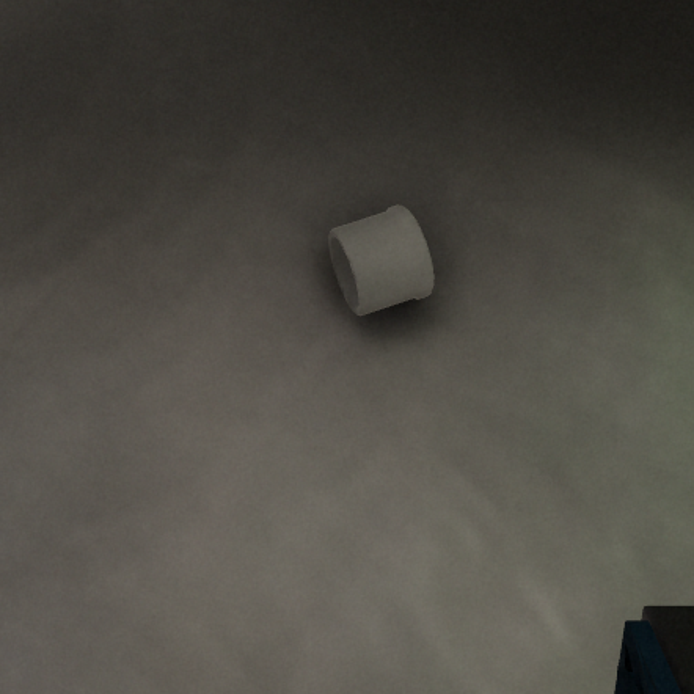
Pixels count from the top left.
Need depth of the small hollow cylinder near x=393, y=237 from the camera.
The small hollow cylinder near x=393, y=237 sits about 8.8 inches away.
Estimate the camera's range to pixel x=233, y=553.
Somewhere near 8.3 inches.
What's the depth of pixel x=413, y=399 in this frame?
The camera is 9.0 inches from pixel x=413, y=399.
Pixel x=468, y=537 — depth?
That's 8.5 inches.
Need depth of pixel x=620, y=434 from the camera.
Around 8.9 inches.
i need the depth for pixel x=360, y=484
Pixel x=360, y=484 sits about 8.6 inches away.
